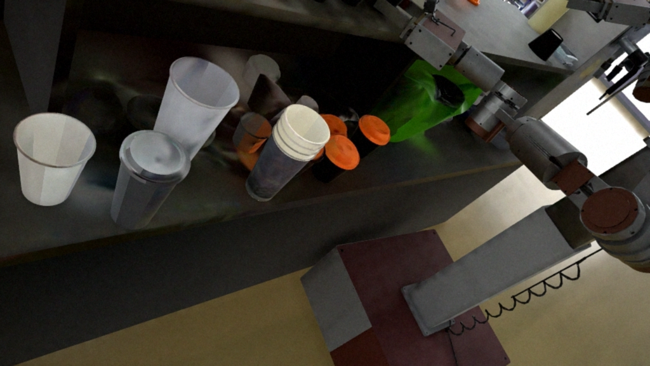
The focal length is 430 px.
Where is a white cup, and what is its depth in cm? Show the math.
Location: (54, 136)
Opposite edges: (50, 112), (64, 200)
Span in the image = sqrt((64 - 50)^2 + (200 - 112)^2) = 89 px
True span: about 12.8 cm
Depth = focal length * true span / span in the image = 430 * 12.8 / 89 = 61.8 cm
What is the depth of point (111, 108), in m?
0.723
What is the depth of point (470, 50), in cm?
80.9
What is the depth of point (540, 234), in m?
1.171
